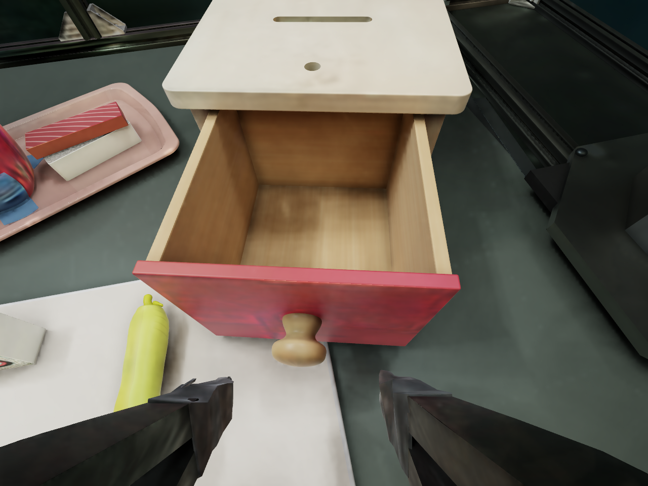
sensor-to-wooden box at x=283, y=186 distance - 23.6 cm
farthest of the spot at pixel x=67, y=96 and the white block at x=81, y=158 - The spot at pixel x=67, y=96
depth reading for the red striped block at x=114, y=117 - 25.6 cm
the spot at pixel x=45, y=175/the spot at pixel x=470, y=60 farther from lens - The spot at pixel x=470, y=60
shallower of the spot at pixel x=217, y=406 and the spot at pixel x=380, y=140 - The spot at pixel x=217, y=406
